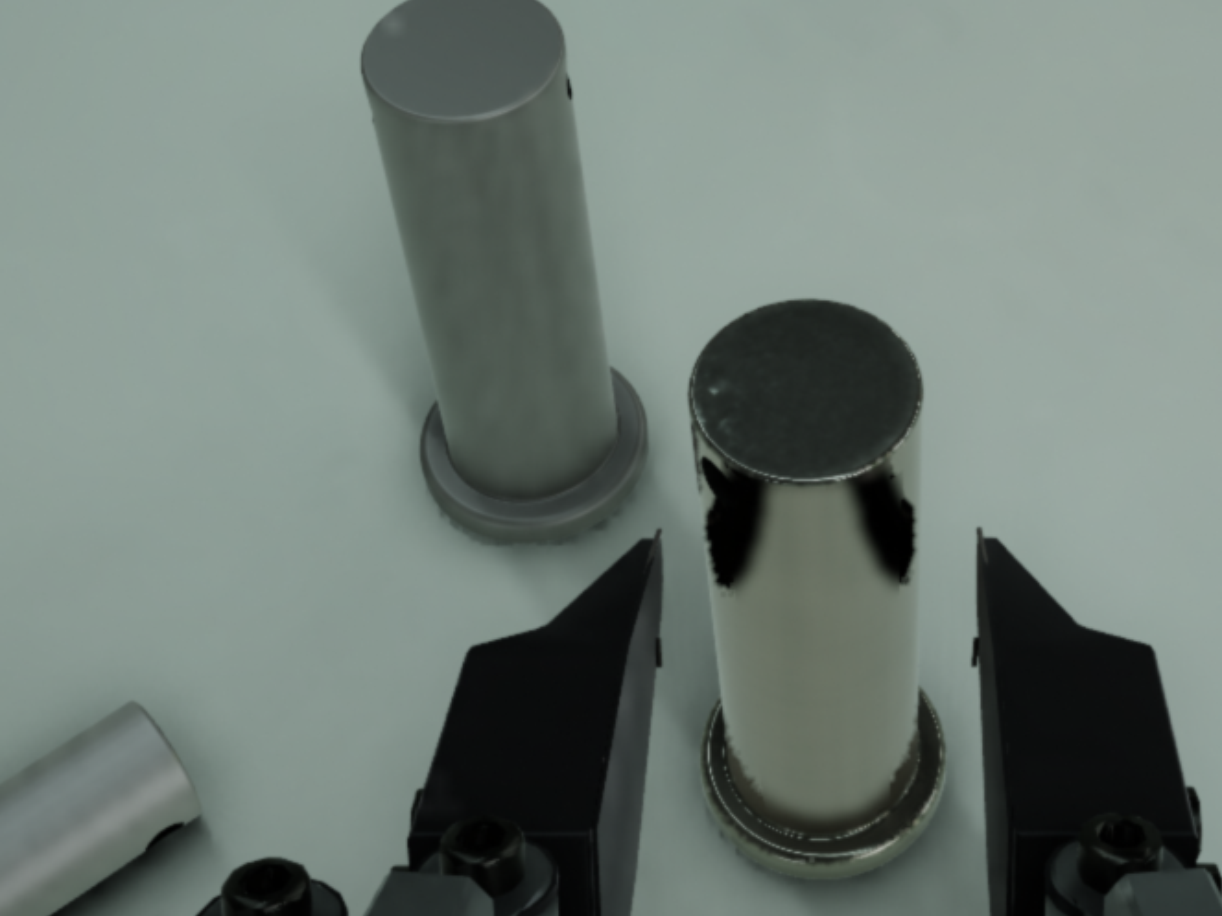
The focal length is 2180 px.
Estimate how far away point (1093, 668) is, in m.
0.167
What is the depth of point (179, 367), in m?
0.266
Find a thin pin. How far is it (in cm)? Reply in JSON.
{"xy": [24, 869], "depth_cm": 20.8}
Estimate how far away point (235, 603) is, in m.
0.243
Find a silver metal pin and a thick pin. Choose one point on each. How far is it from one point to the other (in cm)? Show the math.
Silver metal pin: at (813, 450), depth ~ 17.7 cm
Thick pin: at (487, 113), depth ~ 20.4 cm
Difference in the image plane ~ 4.2 cm
Depth difference = 20.4 - 17.7 = 2.7 cm
Total distance = sqrt(difference in the image plane**2 + depth difference**2) = sqrt(4.2**2 + 2.7**2) = 5.0 cm
